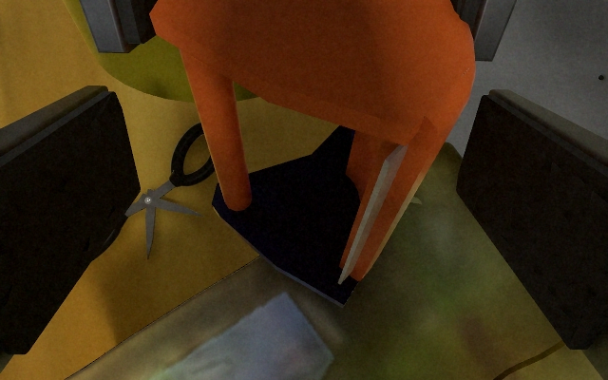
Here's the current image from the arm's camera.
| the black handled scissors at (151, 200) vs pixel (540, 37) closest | the black handled scissors at (151, 200) |
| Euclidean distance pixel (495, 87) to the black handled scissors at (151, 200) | 0.607 m |
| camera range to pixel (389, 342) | 0.102 m |
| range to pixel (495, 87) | 0.631 m |
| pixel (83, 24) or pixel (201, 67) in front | pixel (201, 67) |
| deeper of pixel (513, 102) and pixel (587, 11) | pixel (587, 11) |
